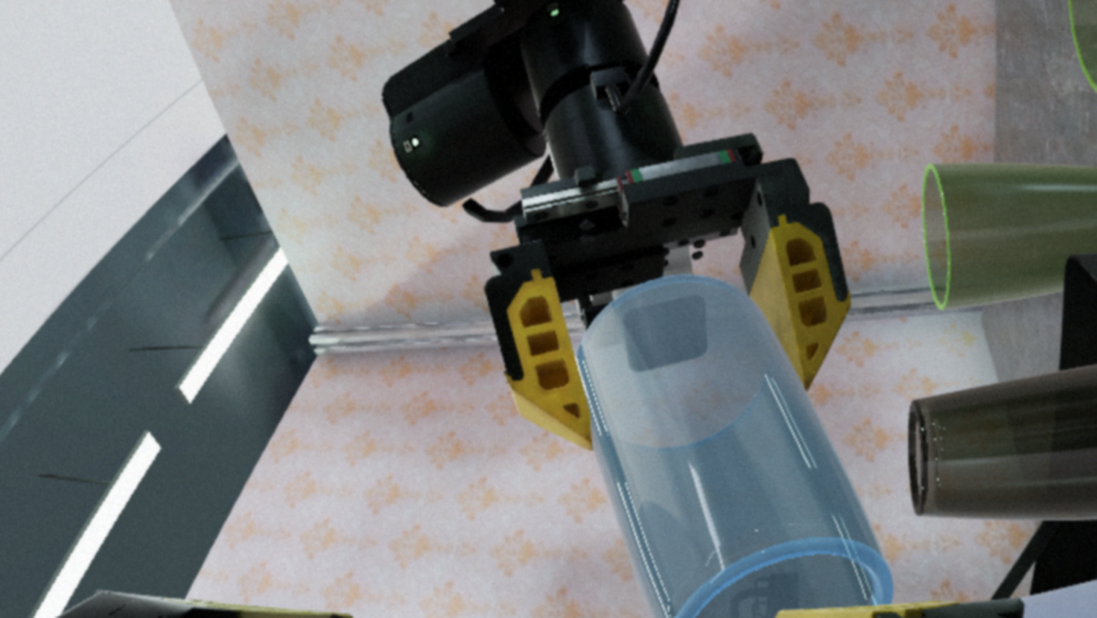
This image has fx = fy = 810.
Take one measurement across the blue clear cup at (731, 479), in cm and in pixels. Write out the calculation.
Actual size ≈ 6.8 cm
Opposite edges: (619, 528), (830, 437)
Apparent size = sqrt((830 - 619)^2 + (528 - 437)^2) = 230 px
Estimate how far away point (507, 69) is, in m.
0.377
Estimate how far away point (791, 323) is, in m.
0.291
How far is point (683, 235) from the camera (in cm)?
33.4
